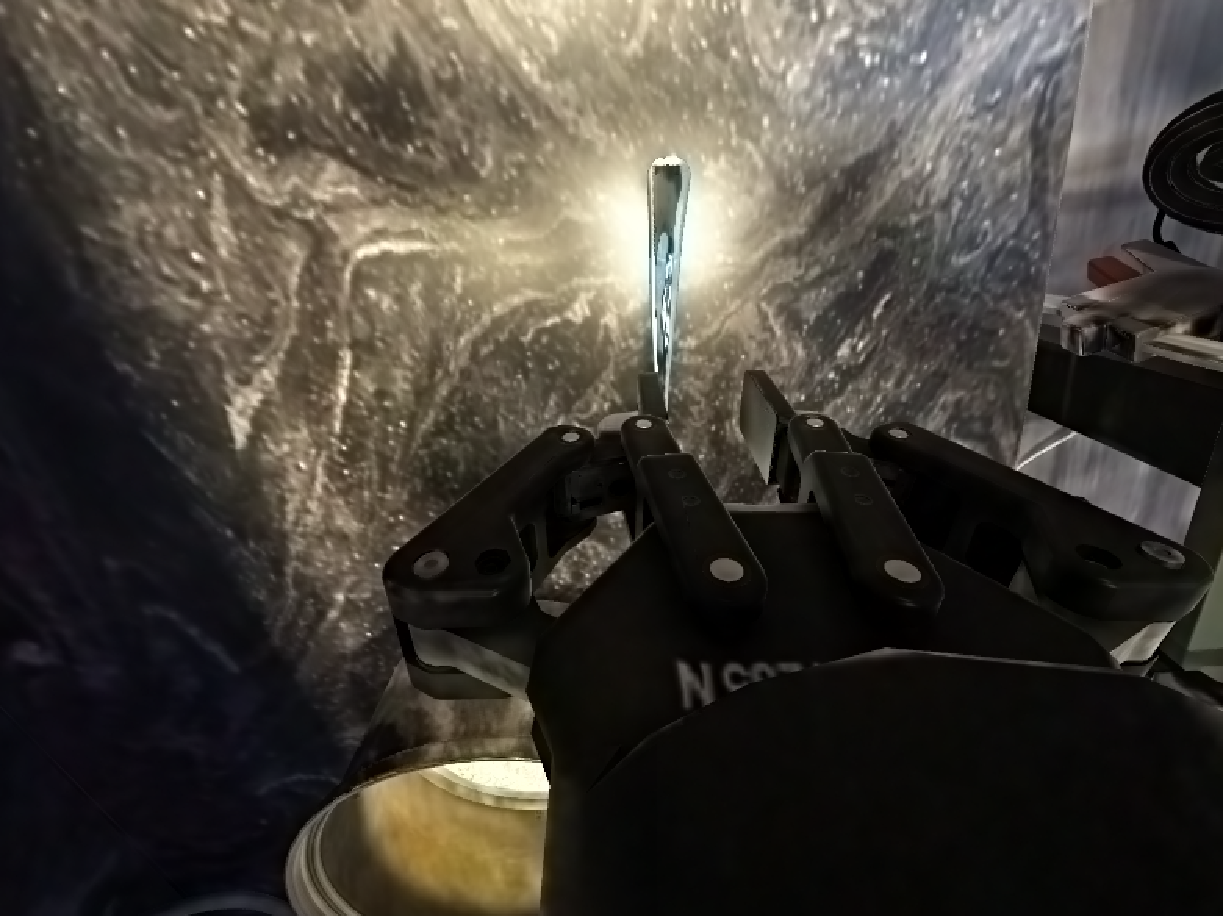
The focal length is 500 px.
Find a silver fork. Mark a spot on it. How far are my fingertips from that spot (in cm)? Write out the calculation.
Where the fingertips would meet: pixel (700, 396), depth ≈ 17.1 cm
Silver fork: pixel (677, 178), depth ≈ 18.8 cm
Ahead = object depth − fingertip depth = 18.8 − 17.1 = 1.7 cm
Right of the fingertips ≈ -0.5 cm
Down from the fingertips ≈ -8.3 cm
Distance = √(ahead² + right² + down²) = √(1.7² + (-0.5)² + (-8.3)²) = 8.5 cm
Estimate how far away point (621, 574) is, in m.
0.08
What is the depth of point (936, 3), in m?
0.17
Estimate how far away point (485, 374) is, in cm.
22.1
